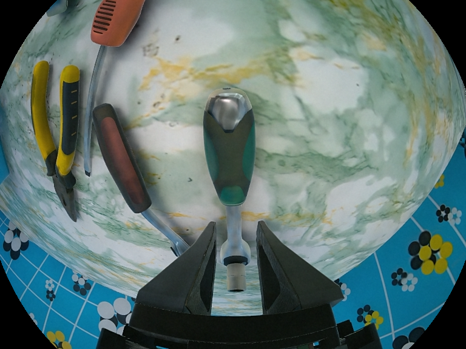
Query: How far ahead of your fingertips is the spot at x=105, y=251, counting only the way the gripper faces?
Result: The spot at x=105, y=251: 1.5 cm.
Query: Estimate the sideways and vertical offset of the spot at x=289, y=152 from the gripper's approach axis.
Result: Move 3.1 cm right and 5.7 cm up.
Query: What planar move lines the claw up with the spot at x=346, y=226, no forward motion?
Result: Roughly 11.5 cm right and 2.4 cm down.
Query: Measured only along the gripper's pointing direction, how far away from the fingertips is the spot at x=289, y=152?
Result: The spot at x=289, y=152: 0.6 cm.
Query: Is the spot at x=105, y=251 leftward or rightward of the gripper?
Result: That's left.
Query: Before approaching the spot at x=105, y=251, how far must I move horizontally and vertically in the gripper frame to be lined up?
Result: It's 18.0 cm left and 8.4 cm down in the gripper's frame.
